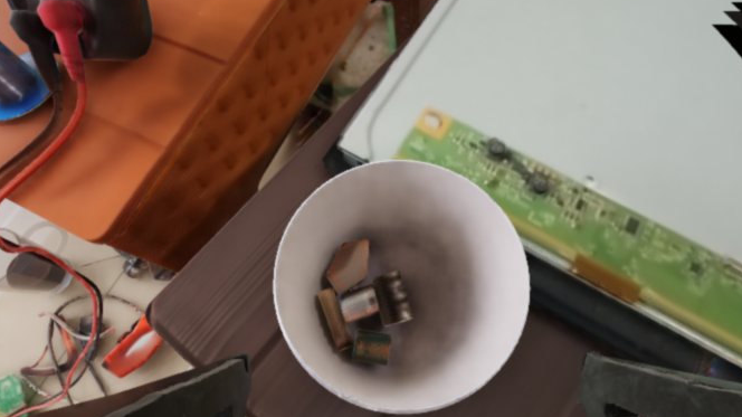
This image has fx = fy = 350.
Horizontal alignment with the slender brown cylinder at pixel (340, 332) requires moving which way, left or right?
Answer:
Left, judging by the image.
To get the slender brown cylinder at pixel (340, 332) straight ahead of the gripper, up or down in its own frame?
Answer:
You'd move down.
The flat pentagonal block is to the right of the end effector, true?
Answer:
No.
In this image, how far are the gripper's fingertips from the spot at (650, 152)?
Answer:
Looks like 0.161 meters.
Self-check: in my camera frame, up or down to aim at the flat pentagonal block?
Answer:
The answer is up.
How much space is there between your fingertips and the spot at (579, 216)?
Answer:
0.113 meters in a straight line.
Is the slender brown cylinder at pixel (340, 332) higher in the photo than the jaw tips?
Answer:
Yes.
